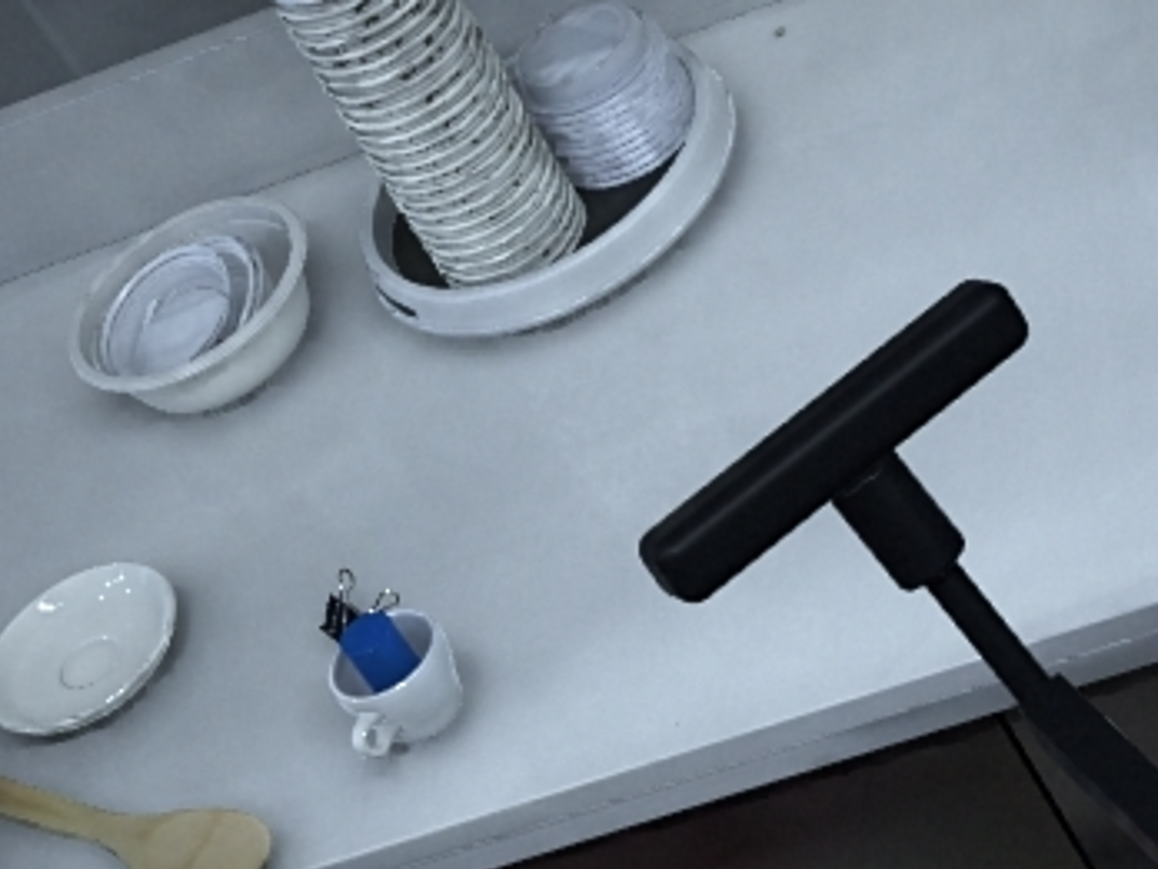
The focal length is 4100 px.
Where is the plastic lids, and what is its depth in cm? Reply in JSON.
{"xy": [554, 71], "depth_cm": 229.5}
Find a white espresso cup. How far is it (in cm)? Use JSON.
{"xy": [414, 710], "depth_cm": 206.5}
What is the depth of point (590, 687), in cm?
207.3
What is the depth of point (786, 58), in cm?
236.5
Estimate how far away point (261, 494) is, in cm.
229.0
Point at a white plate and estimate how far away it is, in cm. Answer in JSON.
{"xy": [81, 627], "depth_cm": 226.3}
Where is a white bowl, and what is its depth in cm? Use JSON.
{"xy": [188, 387], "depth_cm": 232.3}
